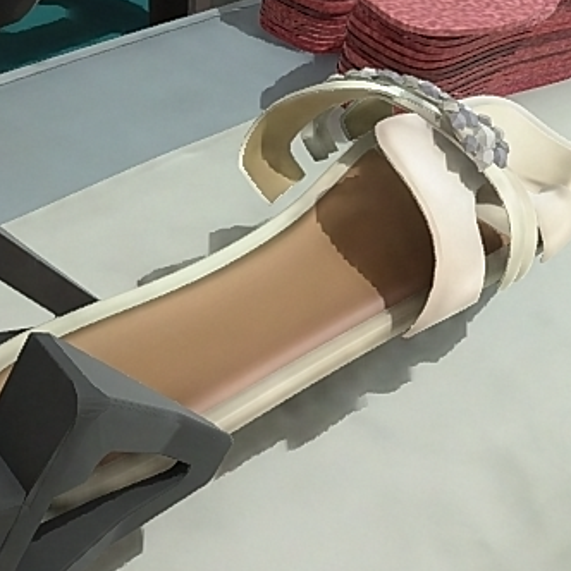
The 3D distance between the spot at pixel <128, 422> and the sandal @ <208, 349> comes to 0.07 m.
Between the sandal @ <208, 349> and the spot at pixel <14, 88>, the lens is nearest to the sandal @ <208, 349>.
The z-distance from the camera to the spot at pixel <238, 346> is 0.23 m.
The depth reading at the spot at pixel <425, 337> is 0.32 m.
